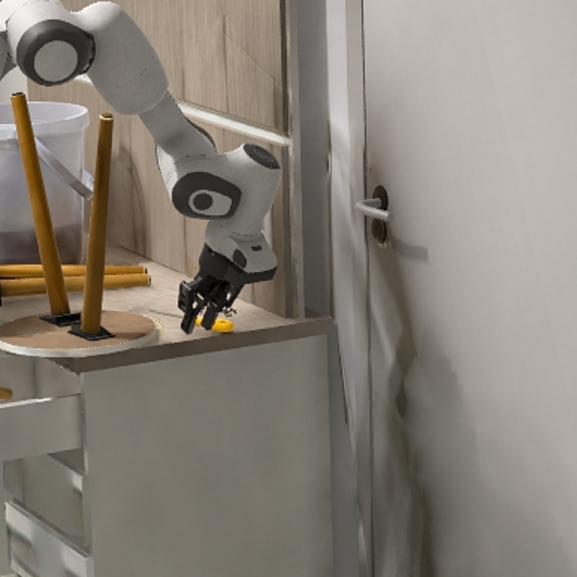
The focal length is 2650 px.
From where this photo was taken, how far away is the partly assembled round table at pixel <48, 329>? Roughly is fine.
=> 4.6 meters
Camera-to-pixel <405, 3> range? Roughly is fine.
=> 4.3 meters
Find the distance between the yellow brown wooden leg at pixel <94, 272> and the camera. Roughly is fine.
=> 4.5 meters
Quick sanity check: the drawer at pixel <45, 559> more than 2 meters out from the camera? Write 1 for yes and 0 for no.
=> 1
